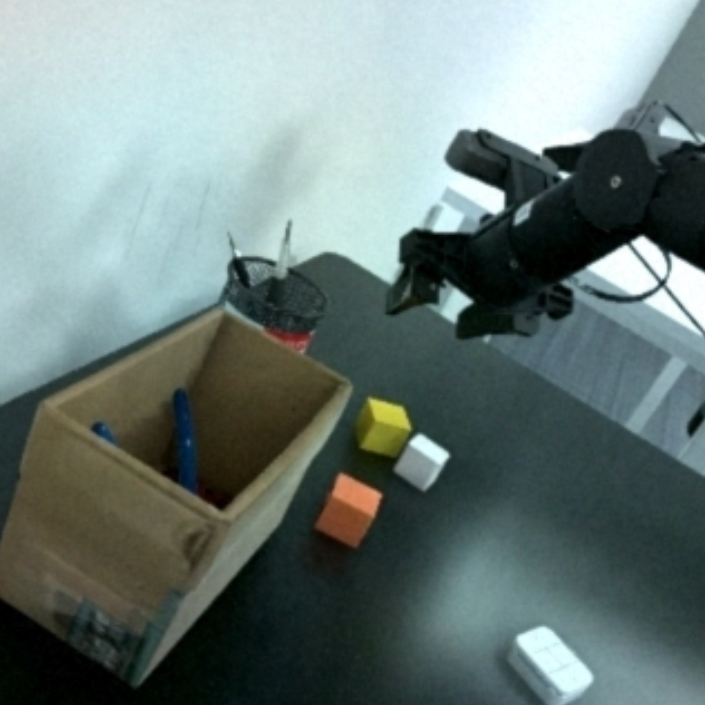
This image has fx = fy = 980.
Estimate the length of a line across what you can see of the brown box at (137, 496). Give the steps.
True size ≈ 22.7 cm
Edge pixels: (49, 629), (251, 325)
Size in the image = √((251 - 49)² + (629 - 325)²) = 365 px
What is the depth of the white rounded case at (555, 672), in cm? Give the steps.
True size ≈ 5.7 cm
Edge pixels: (520, 633), (577, 698)
Size in the image = √((577 - 520)² + (698 - 633)²) = 86 px
Depth = focal length · true size / size in the image = 980 · 5.7 / 86 = 65.0 cm
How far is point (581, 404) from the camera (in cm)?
113.8
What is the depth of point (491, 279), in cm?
67.1
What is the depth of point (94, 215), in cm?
71.3
